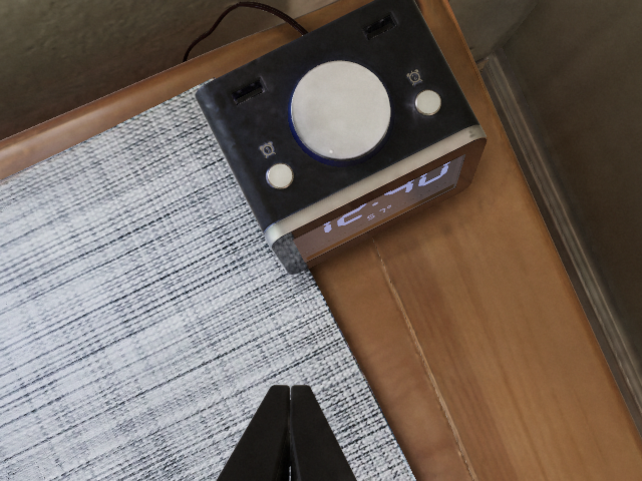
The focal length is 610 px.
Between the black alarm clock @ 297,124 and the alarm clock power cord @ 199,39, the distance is 15 centimetres.
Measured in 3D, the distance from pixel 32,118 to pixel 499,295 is 38 centimetres.
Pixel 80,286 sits 30 centimetres from the camera.
